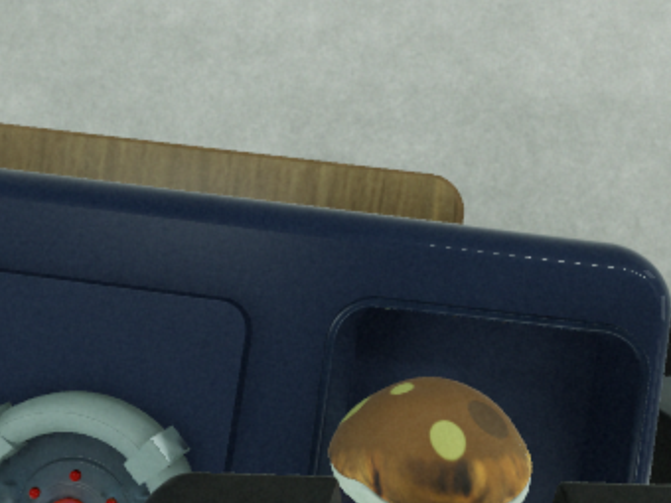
Input: Figure out whether the toy mushroom @ (401, 460) or pixel (56, 117) is nearer the camera.
1: the toy mushroom @ (401, 460)
2: pixel (56, 117)
Output: 1
Input: Tell me: pixel (62, 214) or pixel (648, 490), which is nearer the camera?
1: pixel (62, 214)
2: pixel (648, 490)
Output: 2
Input: For this image, determine the depth of pixel (358, 365).
1: 17.6 cm
2: 8.8 cm
Output: 1
